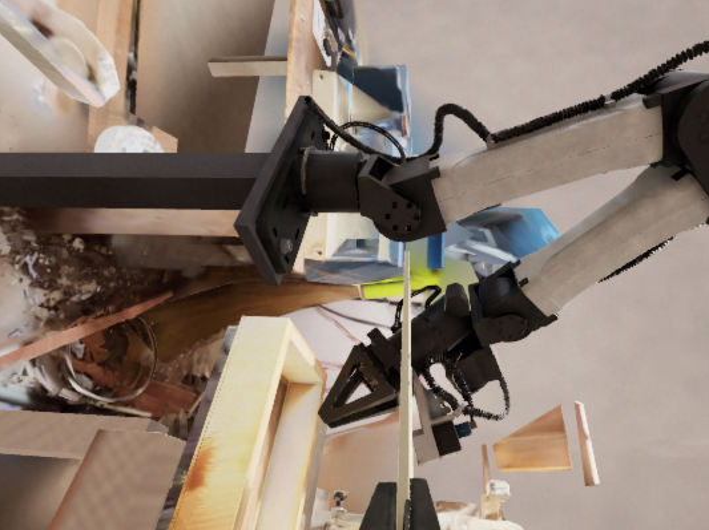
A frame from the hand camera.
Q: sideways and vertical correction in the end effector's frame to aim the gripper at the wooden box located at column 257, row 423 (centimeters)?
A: 10.7 centimeters left / 11.9 centimeters down
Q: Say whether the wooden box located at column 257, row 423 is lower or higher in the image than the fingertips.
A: higher
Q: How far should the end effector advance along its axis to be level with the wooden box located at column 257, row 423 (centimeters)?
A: about 14.0 centimeters
